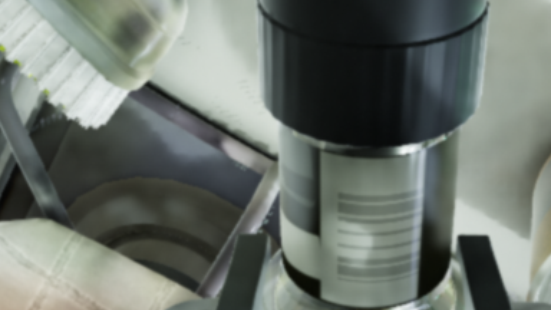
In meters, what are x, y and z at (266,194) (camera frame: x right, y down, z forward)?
(-0.003, 0.014, 0.351)

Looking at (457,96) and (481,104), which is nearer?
(457,96)

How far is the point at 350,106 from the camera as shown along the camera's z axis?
16.0 centimetres

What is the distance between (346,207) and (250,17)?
0.178m

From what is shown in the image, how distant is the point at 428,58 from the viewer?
0.510 feet

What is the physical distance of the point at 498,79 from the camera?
33.2 cm

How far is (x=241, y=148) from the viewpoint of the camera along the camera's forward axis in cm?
36.4

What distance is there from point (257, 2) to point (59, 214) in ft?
0.693

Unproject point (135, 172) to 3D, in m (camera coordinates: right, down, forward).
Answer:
(-0.058, 0.007, 0.415)

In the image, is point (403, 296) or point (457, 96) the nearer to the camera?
point (457, 96)

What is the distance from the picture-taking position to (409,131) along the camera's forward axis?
0.533 ft

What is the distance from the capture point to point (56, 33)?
0.319 metres

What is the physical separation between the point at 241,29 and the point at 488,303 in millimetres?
185

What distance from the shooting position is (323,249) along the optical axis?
182 mm

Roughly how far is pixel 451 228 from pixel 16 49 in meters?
0.182

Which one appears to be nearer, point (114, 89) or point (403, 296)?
point (403, 296)

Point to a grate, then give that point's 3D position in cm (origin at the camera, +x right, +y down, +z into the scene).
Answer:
(7,75), at (-9.1, -2.7, 34.1)

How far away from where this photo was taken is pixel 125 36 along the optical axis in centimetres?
31.9
